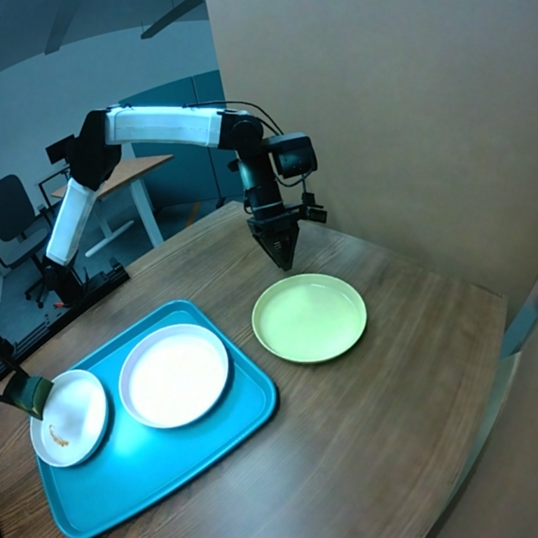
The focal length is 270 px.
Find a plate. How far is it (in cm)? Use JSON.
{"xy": [311, 314], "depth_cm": 44.5}
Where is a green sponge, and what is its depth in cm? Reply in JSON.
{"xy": [33, 396], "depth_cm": 24.1}
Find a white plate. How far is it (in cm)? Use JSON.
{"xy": [72, 402], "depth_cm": 34.6}
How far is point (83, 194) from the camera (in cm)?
36.8
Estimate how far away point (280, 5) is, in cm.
35.5
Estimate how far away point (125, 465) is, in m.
0.270
